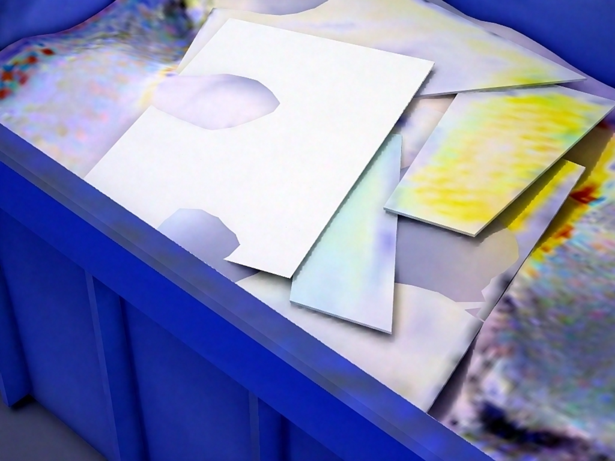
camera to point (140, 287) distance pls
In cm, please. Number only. 61.9
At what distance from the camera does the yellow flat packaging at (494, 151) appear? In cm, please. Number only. 83.6
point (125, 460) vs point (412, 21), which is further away point (412, 21)
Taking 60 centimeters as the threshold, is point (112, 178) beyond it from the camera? yep
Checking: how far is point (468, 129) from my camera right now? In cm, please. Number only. 85.6
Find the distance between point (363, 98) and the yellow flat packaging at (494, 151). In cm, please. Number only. 10.0
